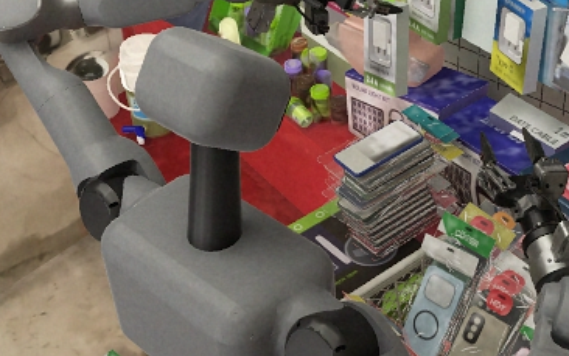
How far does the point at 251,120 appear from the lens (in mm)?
1203

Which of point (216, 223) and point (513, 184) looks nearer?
point (216, 223)

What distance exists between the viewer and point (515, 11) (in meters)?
1.72

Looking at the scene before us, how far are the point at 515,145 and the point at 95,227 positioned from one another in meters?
0.81

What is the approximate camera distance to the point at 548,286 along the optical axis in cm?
133.1

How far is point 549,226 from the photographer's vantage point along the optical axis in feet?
4.52

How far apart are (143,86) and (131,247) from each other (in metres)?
0.26

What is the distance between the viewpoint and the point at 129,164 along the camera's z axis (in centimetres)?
152.3

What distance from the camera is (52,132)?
60.36 inches

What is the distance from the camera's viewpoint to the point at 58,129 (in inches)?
59.89

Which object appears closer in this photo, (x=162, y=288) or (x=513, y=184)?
(x=162, y=288)

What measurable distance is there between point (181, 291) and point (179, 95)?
27.1 centimetres

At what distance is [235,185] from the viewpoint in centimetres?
130.4

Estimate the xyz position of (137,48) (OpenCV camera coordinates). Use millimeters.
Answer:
(-376, -331, 2626)

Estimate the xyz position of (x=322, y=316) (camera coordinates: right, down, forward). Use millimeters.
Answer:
(45, 166, 1250)

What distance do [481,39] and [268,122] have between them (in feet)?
2.47
